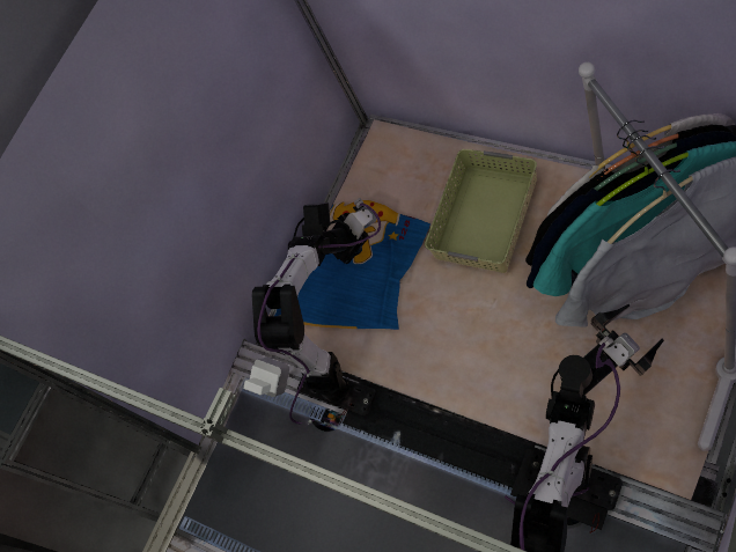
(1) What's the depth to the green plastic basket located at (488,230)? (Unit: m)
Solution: About 2.24 m.
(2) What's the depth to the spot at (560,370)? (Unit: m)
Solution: About 1.66 m.
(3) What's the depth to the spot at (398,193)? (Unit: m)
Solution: About 2.38 m.
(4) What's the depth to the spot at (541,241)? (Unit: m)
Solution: About 1.80 m.
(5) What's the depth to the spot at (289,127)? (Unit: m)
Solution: About 2.27 m.
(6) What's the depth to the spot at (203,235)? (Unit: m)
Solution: About 2.06 m.
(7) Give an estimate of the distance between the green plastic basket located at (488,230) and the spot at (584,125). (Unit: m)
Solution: It's about 0.35 m.
